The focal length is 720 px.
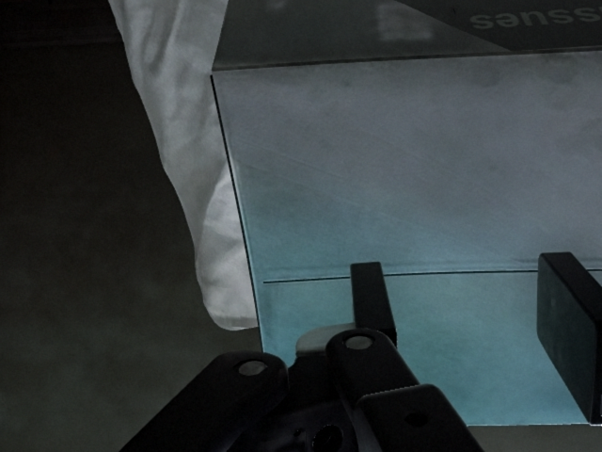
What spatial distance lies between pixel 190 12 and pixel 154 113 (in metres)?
0.071

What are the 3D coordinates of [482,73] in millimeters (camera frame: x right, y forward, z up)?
(40, 161, 34)

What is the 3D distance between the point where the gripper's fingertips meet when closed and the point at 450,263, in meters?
0.026

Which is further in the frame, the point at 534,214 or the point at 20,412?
the point at 20,412

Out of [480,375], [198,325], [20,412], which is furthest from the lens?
[198,325]

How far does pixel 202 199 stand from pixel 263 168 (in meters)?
0.181

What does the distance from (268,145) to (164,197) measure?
1.822 ft

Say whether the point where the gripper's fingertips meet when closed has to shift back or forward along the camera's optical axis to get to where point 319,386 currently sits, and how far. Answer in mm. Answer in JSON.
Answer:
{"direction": "back", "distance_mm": 48}

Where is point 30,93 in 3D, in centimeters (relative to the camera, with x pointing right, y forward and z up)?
(-32.4, 86.6, 15.8)

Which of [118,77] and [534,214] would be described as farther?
[118,77]

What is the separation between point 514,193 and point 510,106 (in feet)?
0.080

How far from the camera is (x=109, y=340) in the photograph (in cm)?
58.9

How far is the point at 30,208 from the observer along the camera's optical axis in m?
0.714

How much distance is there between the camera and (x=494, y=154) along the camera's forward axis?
0.174 m

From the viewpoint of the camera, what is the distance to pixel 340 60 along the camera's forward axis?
0.529 feet

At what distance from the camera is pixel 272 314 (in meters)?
0.206

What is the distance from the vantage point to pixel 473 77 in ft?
0.532

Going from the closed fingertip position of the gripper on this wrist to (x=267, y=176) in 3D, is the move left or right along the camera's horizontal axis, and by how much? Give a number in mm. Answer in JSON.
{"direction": "left", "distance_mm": 45}

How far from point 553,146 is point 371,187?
0.044m

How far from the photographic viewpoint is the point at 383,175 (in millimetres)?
178

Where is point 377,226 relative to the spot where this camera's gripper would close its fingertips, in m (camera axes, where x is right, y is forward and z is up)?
(-0.017, 0.018, 0.016)

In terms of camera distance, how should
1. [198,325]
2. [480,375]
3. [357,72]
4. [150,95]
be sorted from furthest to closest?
[198,325]
[150,95]
[480,375]
[357,72]

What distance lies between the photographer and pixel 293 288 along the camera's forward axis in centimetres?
20.0

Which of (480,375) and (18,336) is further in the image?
(18,336)

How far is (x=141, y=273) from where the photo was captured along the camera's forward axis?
64.1cm

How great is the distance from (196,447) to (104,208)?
25.03 inches

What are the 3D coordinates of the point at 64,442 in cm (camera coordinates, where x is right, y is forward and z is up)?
(-17.1, 52.4, -15.6)
